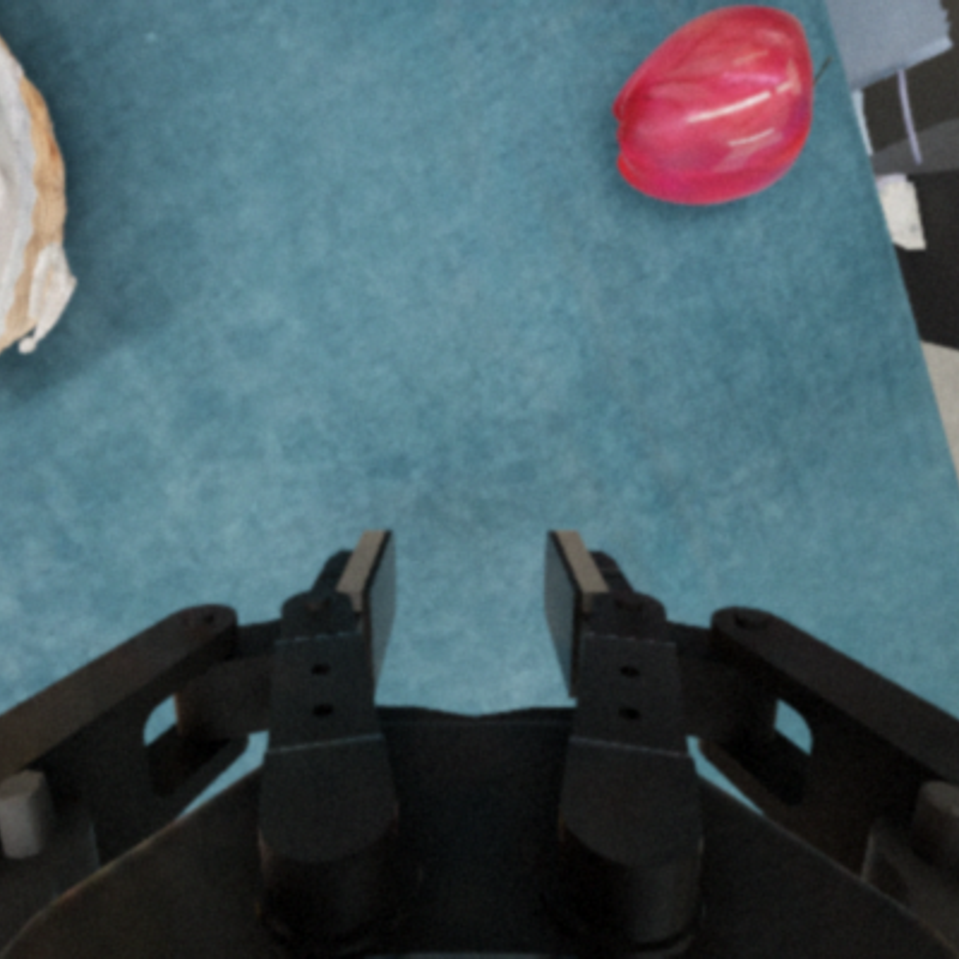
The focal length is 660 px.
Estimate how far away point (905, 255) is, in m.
0.54
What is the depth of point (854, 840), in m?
0.08
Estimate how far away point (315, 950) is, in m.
0.05
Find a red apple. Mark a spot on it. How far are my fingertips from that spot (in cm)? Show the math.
Where the fingertips would meet: at (470, 579), depth ≈ 15.4 cm
Red apple: at (696, 130), depth ≈ 28.8 cm
Forward = object depth − fingertip depth = 28.8 − 15.4 = 13.4 cm
Right of the fingertips ≈ 10.3 cm
Down from the fingertips ≈ -17.5 cm
Distance = √(forward² + right² + down²) = √(13.4² + 10.3² + (-17.5)²) = 24.3 cm
